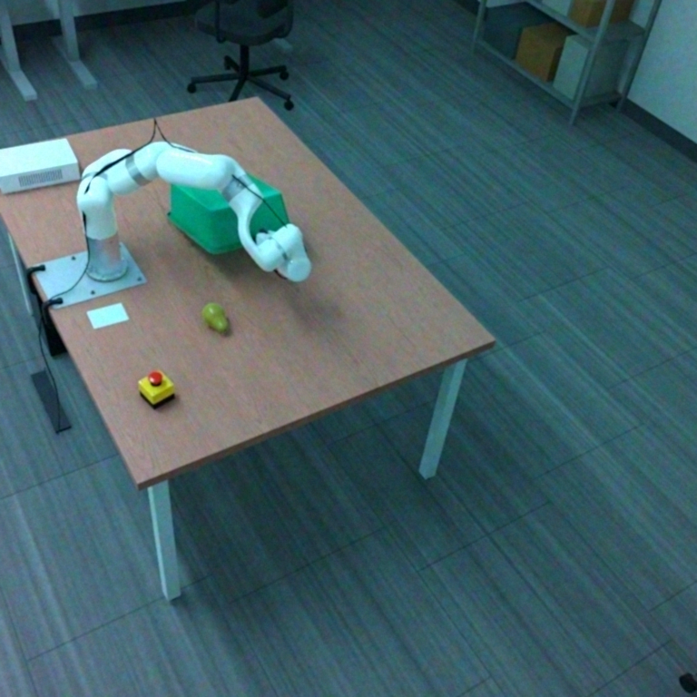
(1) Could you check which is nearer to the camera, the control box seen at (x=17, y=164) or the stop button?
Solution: Going with the stop button.
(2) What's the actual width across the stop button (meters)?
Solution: Around 0.08 meters, I'd say.
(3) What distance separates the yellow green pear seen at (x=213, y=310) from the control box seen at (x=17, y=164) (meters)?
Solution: About 0.98 meters, straight-line.
